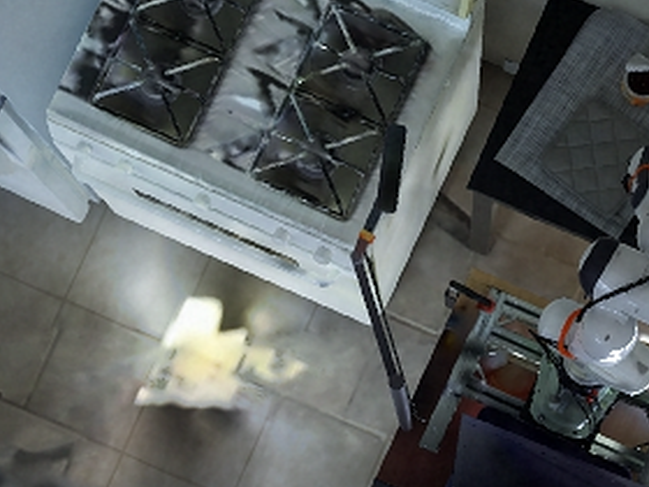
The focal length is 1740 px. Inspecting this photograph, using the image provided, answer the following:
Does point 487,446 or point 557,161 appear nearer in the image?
point 487,446

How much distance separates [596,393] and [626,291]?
1.919 ft

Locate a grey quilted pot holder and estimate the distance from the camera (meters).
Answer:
[594, 170], 3.867 meters

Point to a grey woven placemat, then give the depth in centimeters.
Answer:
(599, 68), 392.3 centimeters

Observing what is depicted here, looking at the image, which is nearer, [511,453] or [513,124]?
[511,453]

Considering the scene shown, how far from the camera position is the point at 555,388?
3657 millimetres

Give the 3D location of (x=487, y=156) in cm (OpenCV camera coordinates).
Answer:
(36.6, -19.5, 390.2)

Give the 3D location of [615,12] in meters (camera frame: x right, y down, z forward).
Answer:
(0.654, -0.518, 3.925)

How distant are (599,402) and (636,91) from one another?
0.734 metres

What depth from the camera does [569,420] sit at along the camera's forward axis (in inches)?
144.59

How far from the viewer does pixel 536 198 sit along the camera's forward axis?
152.57 inches

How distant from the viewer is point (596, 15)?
3.944 m

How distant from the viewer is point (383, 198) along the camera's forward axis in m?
3.319

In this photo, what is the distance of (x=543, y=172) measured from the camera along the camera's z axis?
12.737 feet

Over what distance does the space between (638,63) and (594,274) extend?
907 millimetres

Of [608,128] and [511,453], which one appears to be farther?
[608,128]

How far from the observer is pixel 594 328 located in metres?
3.134

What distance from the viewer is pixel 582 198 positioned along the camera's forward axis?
3857 mm

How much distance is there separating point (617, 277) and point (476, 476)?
733mm
